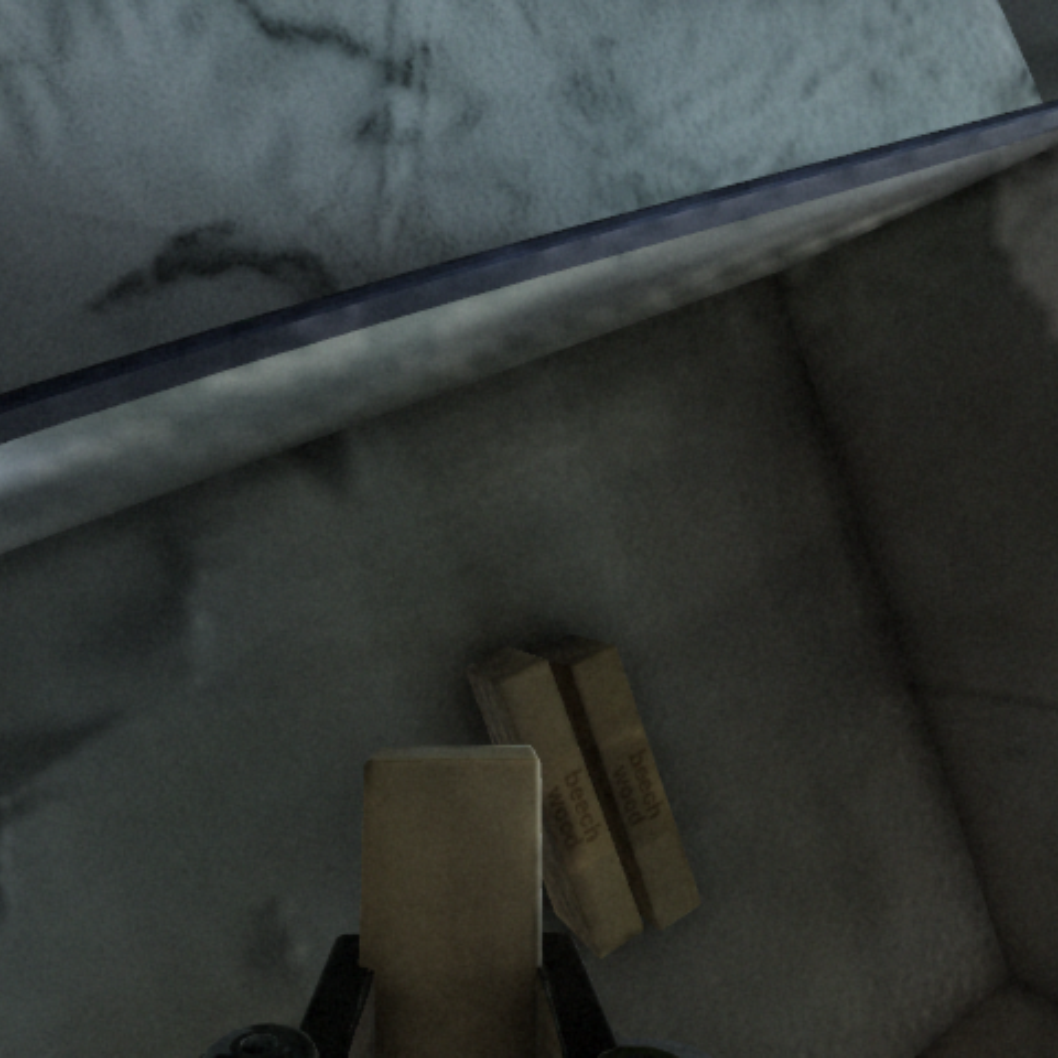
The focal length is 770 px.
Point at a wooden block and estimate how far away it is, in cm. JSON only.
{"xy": [417, 895], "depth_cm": 10.5}
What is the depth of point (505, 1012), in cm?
10.3
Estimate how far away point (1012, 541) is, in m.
0.212
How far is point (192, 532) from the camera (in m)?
0.187
